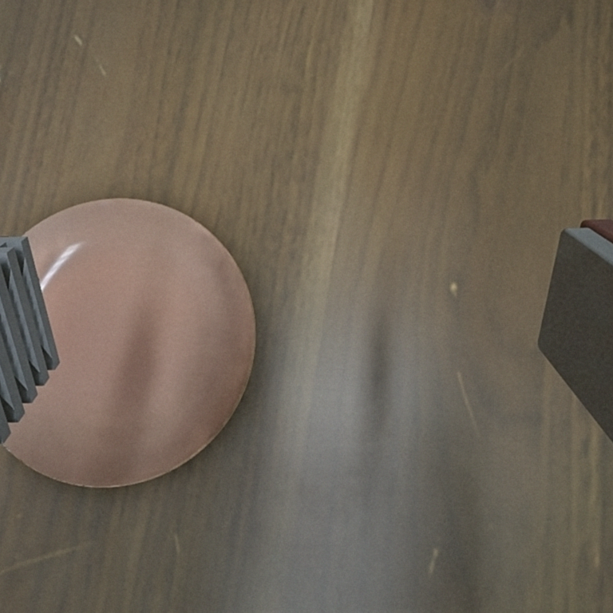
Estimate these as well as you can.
how much to nudge the hand left or right for the point at (530, 603) Answer: Right 0.079 m.
how much to nudge the hand left or right for the point at (492, 292) Answer: Right 0.073 m.
how much to nudge the hand left or right for the point at (389, 360) Answer: Right 0.036 m.
up or down in the cam view to aim at the point at (530, 603) Answer: Down.
Relative to the claw's center line in the wrist camera, how far up or down is the point at (389, 360)? Answer: Down 0.070 m.
